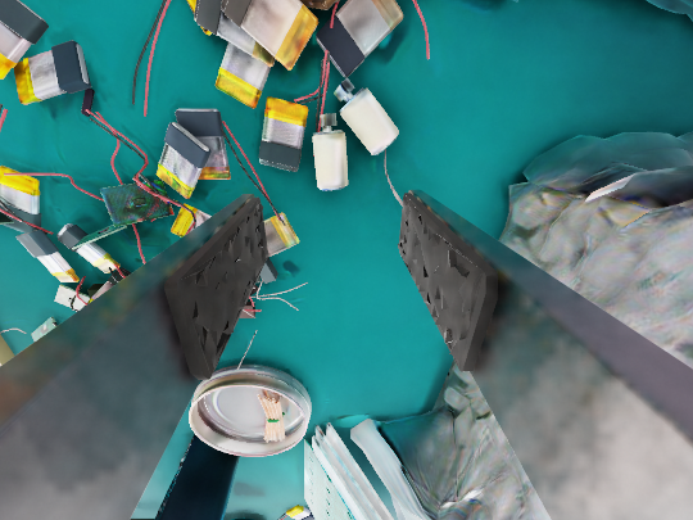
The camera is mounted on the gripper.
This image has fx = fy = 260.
the round tin at x=259, y=420 compared to the battery at x=288, y=154, nearer	The battery.
viewer distance to the cream motor at x=336, y=149	112 mm.
extra depth of the spot at pixel x=263, y=84 over the spot at pixel x=227, y=216	45 mm.
